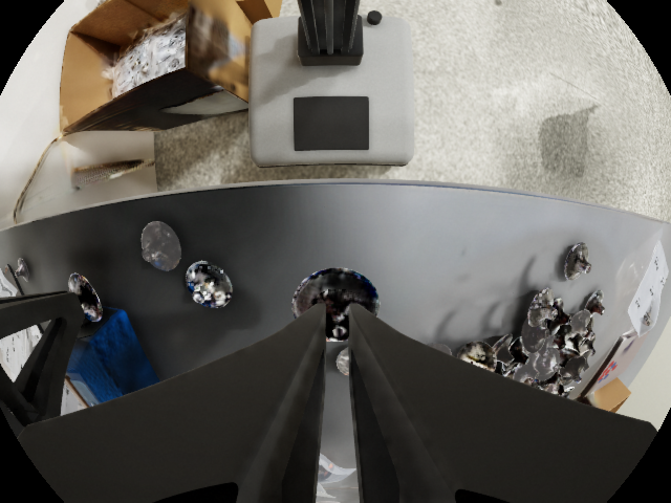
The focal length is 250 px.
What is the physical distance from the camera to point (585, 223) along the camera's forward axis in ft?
0.404

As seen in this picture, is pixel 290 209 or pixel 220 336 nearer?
pixel 290 209

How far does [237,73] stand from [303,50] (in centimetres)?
20.1

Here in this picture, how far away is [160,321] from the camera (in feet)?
0.492

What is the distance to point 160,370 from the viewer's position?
171mm

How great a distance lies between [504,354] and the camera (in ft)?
0.462

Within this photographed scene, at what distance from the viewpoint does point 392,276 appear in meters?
0.136

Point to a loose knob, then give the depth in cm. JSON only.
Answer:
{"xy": [216, 286], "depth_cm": 12.8}

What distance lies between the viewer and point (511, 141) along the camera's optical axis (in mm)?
781

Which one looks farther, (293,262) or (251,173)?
(251,173)

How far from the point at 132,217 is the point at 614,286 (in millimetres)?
418

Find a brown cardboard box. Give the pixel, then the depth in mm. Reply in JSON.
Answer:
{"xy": [91, 97], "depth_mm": 389}

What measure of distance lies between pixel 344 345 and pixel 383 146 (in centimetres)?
60.4

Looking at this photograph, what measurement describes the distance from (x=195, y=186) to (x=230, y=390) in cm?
101.4

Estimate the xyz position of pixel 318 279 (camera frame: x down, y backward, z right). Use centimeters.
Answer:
(0.9, -8.0, -0.5)

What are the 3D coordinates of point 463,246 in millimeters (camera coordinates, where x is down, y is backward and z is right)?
(-3, -130, 72)

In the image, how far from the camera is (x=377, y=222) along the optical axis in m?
0.125

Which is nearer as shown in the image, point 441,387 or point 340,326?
point 441,387

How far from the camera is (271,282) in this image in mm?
137
